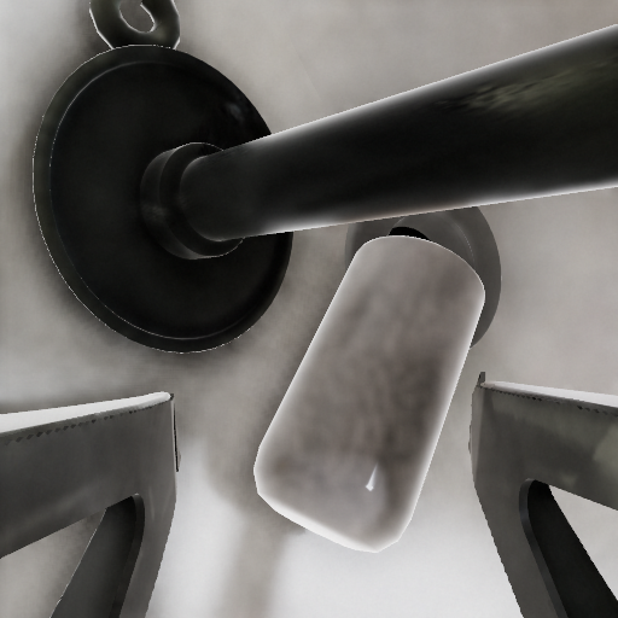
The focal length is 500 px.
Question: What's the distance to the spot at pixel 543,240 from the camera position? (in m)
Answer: 0.147 m

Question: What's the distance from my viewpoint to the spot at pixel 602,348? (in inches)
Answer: 5.7 in

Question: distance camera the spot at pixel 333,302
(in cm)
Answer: 9.9 cm

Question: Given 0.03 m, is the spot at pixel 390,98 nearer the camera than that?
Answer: No

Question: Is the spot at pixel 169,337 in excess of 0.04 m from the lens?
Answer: Yes

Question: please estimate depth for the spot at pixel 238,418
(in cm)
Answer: 9.9 cm

